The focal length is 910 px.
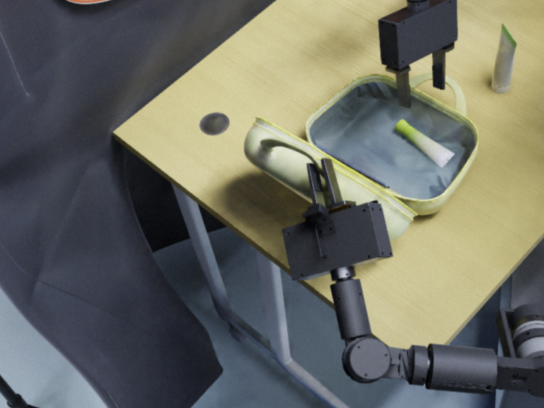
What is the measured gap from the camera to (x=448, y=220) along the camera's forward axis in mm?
1692

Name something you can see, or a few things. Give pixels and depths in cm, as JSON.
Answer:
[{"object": "white tube", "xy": [508, 51], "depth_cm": 175.3}]

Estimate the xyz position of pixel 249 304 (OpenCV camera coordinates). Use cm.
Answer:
(-6.1, 27.3, 248.7)

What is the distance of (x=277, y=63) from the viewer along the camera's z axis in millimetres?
1958

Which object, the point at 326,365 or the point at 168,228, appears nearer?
the point at 326,365

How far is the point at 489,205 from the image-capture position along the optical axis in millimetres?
1702

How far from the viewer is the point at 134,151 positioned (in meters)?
1.87

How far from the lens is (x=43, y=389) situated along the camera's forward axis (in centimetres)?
240.4

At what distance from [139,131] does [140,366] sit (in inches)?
21.49

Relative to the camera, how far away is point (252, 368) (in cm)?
238.0

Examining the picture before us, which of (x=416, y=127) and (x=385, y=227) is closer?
(x=385, y=227)

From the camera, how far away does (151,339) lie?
2.07 m

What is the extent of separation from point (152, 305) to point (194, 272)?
511mm

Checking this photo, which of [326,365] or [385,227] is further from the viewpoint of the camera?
[326,365]

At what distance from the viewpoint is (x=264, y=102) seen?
1.90 metres

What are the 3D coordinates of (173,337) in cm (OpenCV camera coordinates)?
(-23.0, 31.2, 213.9)

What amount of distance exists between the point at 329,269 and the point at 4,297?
1.47 metres

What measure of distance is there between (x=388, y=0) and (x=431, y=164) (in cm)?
47.1
